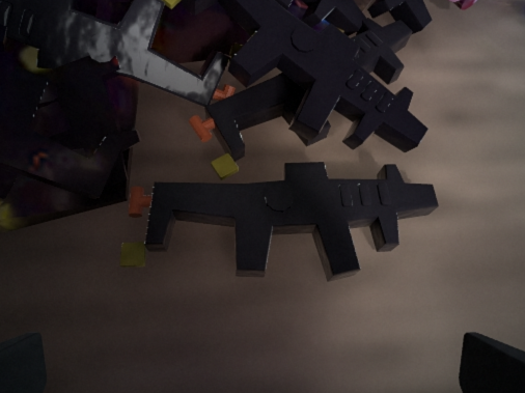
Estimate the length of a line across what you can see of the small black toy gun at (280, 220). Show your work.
Real span ≈ 9.4 cm
Endpoints: (128, 216), (398, 224)
Apparent span = √((398 - 128)² + (224 - 216)²) = 270 px
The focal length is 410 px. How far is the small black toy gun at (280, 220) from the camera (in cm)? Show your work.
Depth = focal length × real span / apparent span = 410 × 9.4 / 270 = 14.3 cm
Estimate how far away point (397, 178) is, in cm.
15.2
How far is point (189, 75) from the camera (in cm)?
16.0
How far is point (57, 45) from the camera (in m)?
0.143
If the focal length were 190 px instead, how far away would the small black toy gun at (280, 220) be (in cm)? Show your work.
Depth = focal length × real span / apparent span = 190 × 9.4 / 270 = 6.6 cm
